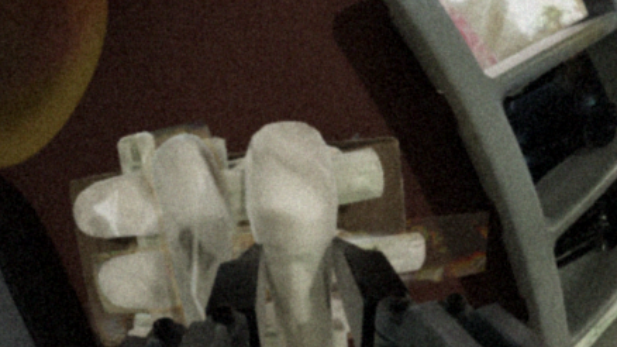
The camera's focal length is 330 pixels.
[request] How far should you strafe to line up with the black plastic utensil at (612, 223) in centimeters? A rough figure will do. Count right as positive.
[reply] 36
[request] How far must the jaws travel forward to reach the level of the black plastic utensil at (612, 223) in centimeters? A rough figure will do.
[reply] 9
